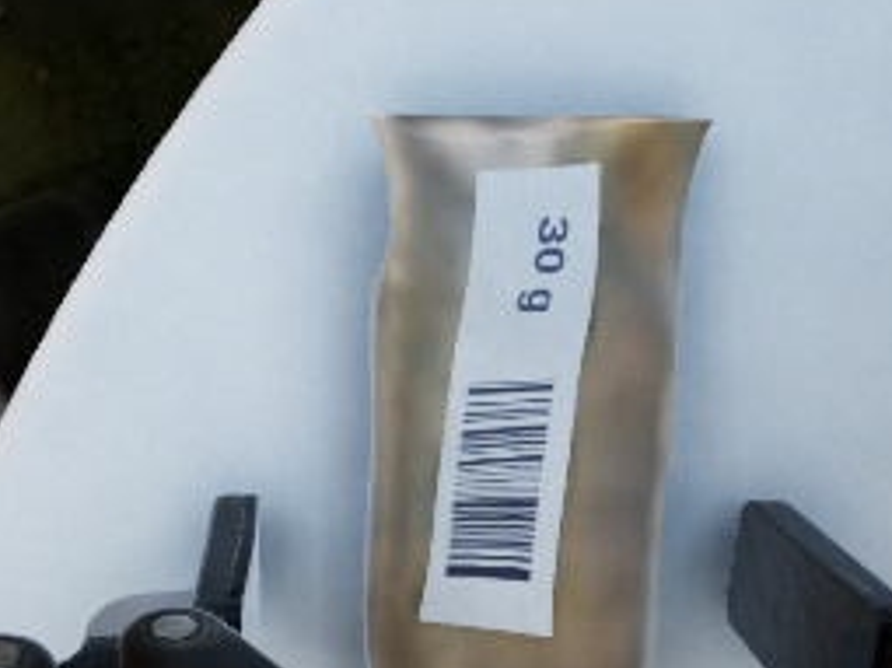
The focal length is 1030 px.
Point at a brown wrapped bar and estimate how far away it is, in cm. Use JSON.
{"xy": [515, 267], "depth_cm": 12.7}
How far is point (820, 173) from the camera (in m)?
0.145
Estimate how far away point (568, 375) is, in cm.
13.5
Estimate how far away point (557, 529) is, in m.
0.142
